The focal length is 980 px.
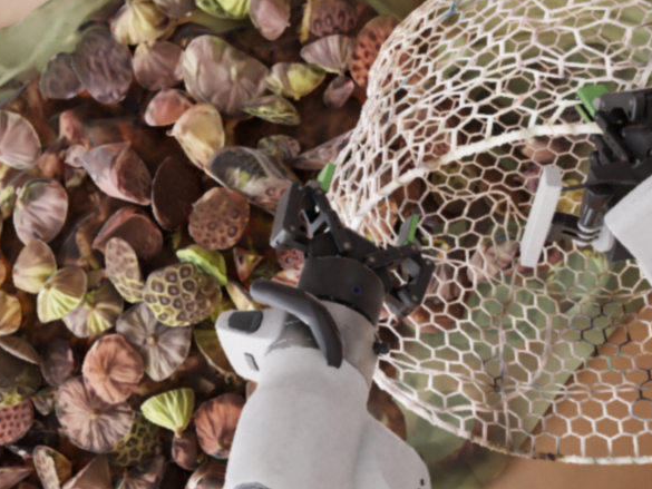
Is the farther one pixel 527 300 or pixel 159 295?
pixel 527 300

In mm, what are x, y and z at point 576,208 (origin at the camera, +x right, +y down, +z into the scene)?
(423, -60, 1635)

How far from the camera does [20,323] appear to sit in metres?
1.69

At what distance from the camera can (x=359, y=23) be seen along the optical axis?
1.73m

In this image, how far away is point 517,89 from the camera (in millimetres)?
1694

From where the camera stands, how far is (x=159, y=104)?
1.69 meters

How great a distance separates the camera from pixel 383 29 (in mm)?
1659

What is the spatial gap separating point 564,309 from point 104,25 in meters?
1.00

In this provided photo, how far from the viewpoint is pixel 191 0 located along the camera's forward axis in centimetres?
182.1

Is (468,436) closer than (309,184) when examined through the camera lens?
No

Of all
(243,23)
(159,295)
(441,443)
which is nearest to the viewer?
(159,295)

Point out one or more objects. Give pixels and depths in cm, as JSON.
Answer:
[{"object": "mesh basket", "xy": [409, 398], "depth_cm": 122.4}]

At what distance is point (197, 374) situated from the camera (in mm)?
1691

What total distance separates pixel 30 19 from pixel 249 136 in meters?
0.51

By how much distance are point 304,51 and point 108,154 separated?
1.224 ft

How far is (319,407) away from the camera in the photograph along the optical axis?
69.9 centimetres

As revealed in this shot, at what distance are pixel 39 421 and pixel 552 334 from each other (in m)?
0.90

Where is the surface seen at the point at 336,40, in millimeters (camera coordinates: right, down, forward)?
(17, -345, 1650)
